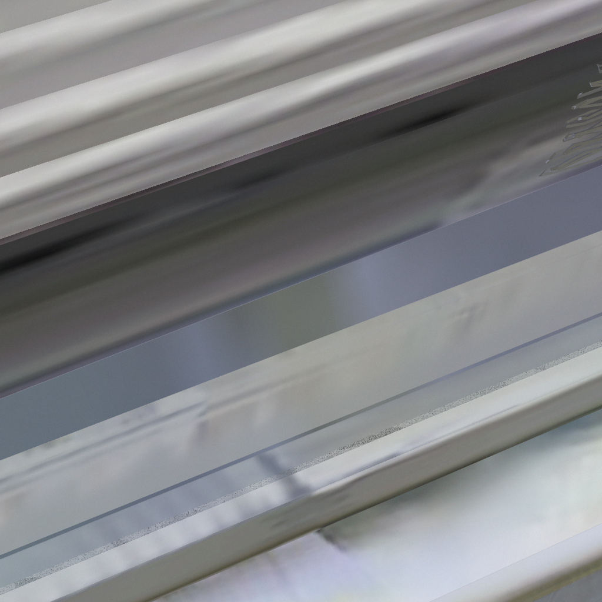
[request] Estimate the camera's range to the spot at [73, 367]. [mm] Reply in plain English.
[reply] I'd say 385 millimeters.
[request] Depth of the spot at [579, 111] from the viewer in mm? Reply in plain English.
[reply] Maybe 406 millimeters.
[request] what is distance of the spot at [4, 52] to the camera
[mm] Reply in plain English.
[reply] Roughly 298 millimeters from the viewpoint.
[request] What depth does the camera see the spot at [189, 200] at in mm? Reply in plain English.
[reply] About 357 millimeters.
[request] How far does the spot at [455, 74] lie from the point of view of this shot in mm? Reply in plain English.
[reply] It's 375 millimeters away.
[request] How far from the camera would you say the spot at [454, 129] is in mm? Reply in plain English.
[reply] Roughly 383 millimeters from the viewpoint.
